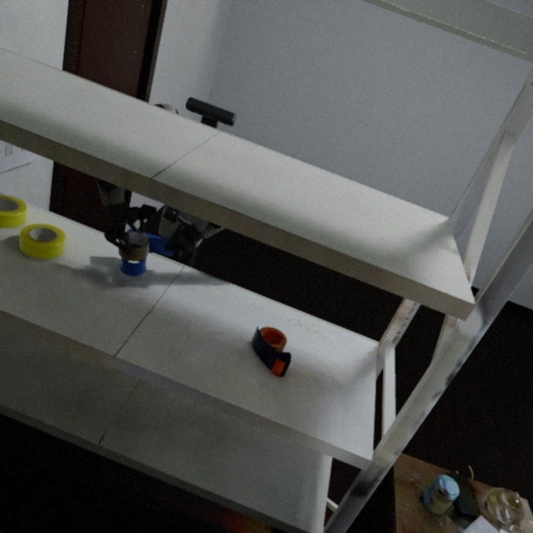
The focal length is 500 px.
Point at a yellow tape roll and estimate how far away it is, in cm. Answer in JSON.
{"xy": [26, 245], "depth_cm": 148.7}
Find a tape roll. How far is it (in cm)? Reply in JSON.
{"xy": [139, 251], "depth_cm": 145.3}
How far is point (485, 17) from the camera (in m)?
0.777
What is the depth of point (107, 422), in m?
1.530
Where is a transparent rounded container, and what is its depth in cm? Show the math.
Position in the image: (500, 505)
Opposite edges: (491, 512), (520, 500)
Apparent size = √((520 - 491)² + (512 - 500)²) = 31 px
Real size ≈ 11.4 cm
Distance from the camera = focal length × real size / apparent size = 500 × 11.4 / 31 = 183.9 cm
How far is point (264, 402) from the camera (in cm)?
130.4
